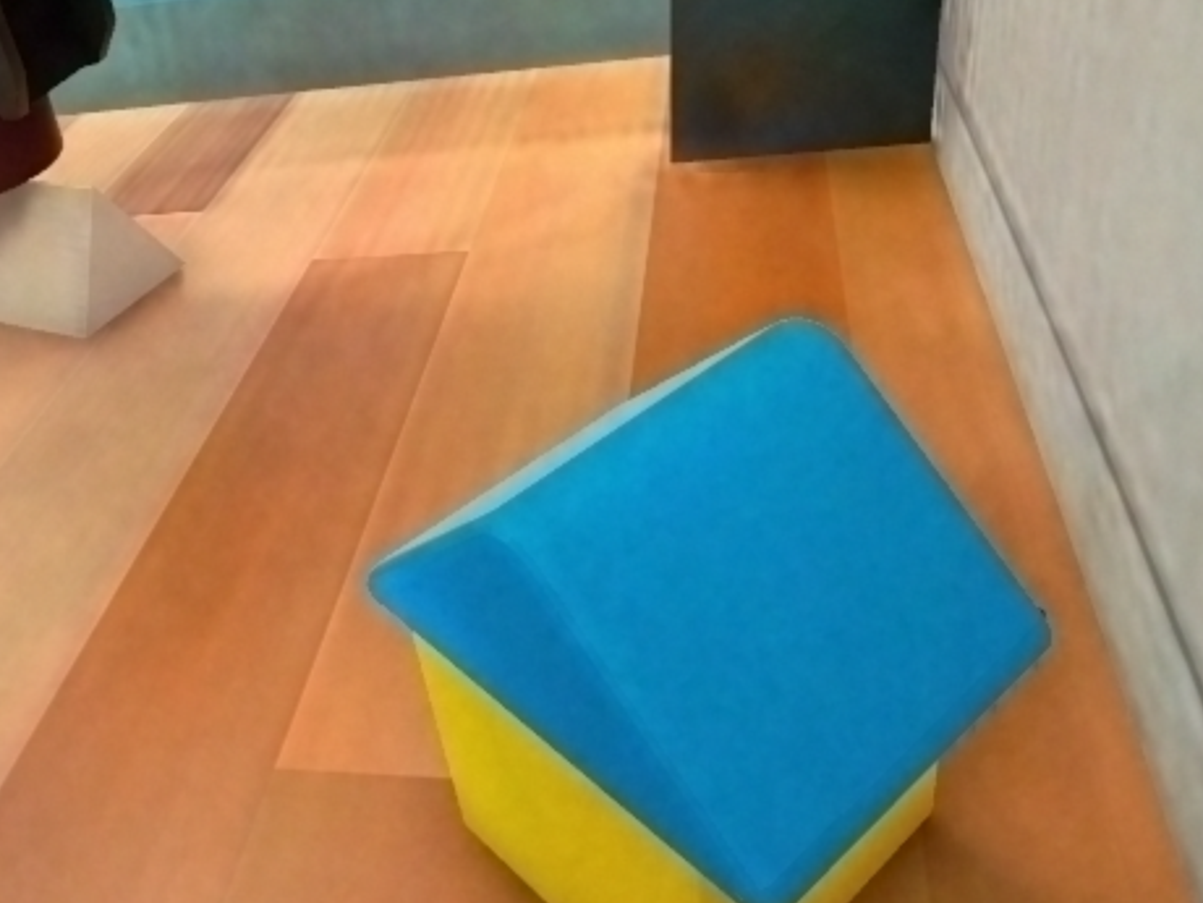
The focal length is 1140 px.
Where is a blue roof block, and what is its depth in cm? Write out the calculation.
Position in the image: (754, 668)
Opposite edges: (572, 434), (917, 779)
Size in the image = sqrt((917 - 572)^2 + (779 - 434)^2) = 488 px
Actual size: about 2.9 cm
Distance = focal length * actual size / size in the image = 1140 * 2.9 / 488 = 6.8 cm
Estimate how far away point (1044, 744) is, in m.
0.102
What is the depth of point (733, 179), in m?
0.202
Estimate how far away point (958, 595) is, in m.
0.071
